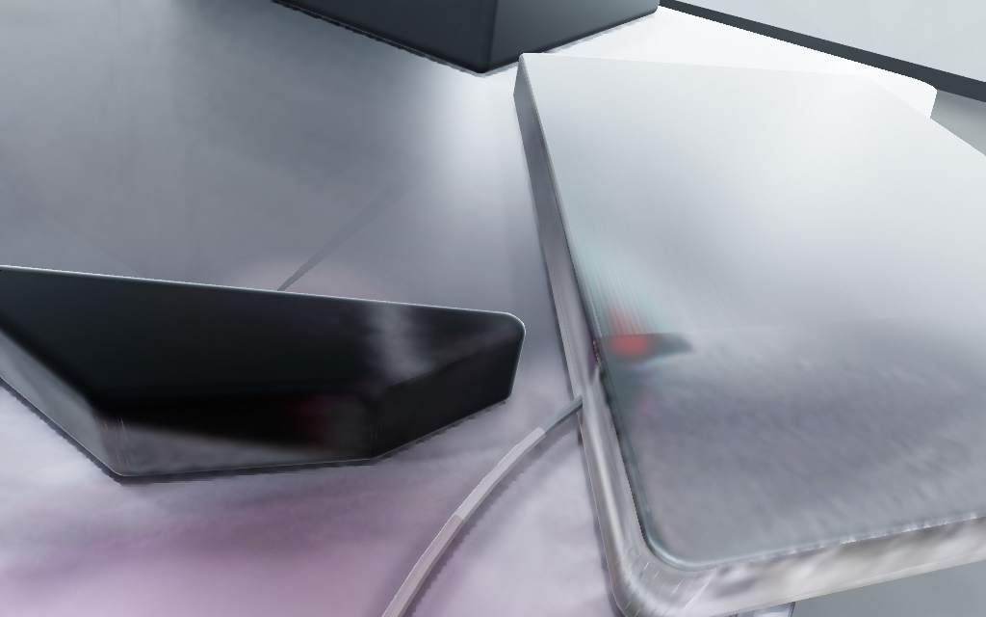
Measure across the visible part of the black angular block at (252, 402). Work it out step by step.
Actual size ≈ 4.5 cm
Edge pixels: (247, 468), (263, 290)
Apparent size = √((263 - 247)² + (468 - 290)²) = 179 px
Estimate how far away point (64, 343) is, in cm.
14.4
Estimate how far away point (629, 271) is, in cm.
20.6
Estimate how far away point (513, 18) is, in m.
0.41
